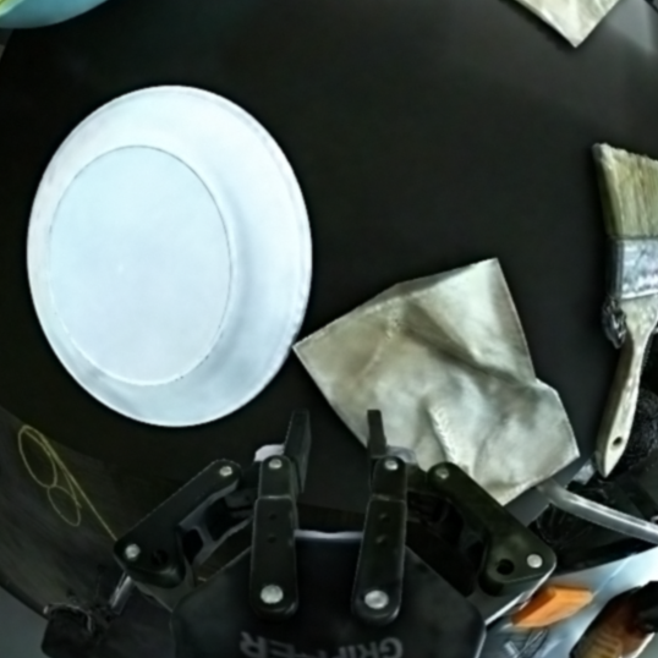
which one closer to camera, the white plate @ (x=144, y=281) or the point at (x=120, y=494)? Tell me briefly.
Looks like the white plate @ (x=144, y=281).
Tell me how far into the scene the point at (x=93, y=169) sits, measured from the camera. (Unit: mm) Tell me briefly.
133 millimeters.
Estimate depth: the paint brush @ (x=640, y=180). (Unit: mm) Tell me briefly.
115 millimeters from the camera.
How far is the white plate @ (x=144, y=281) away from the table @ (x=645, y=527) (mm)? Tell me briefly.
Close to 320 millimeters.
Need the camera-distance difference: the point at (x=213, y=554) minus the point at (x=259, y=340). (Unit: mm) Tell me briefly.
I'd say 1093 millimeters.
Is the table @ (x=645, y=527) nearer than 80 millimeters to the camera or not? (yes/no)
No.
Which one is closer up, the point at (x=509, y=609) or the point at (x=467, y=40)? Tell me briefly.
The point at (x=509, y=609) is closest.
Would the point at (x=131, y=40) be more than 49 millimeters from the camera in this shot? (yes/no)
Yes.
